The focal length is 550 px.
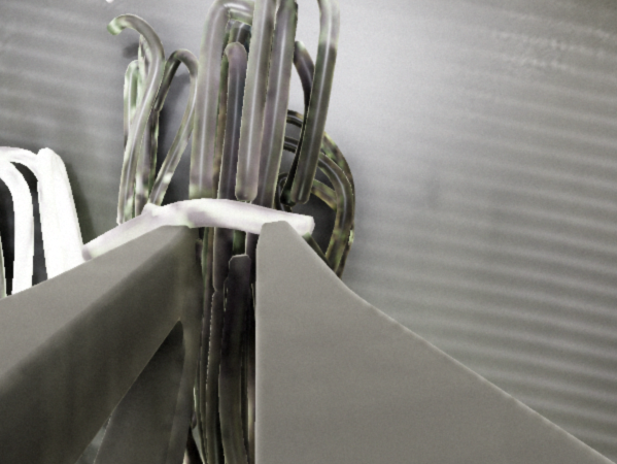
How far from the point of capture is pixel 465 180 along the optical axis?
0.496 feet

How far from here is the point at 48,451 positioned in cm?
3.3

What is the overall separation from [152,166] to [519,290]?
103 millimetres

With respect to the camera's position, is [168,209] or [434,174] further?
[434,174]

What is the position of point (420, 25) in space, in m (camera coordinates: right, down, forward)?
(0.030, -0.056, 0.145)

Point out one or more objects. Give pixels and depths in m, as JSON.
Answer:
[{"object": "tied black cable", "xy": [139, 116], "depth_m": 0.123}, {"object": "white bundled cable", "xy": [50, 188], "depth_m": 0.128}]

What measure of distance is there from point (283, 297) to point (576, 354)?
0.465ft

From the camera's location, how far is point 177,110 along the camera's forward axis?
0.480ft

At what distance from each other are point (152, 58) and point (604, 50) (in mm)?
118

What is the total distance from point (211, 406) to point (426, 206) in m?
0.087

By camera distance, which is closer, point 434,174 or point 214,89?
point 214,89

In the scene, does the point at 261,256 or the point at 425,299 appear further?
the point at 425,299

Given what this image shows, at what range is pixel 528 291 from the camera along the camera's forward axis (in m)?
0.156

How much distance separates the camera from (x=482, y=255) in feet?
0.505

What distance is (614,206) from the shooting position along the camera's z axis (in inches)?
6.03

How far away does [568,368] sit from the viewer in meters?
0.159

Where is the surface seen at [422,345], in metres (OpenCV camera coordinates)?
(0.007, 0.006, 0.033)

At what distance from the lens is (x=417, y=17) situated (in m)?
0.145
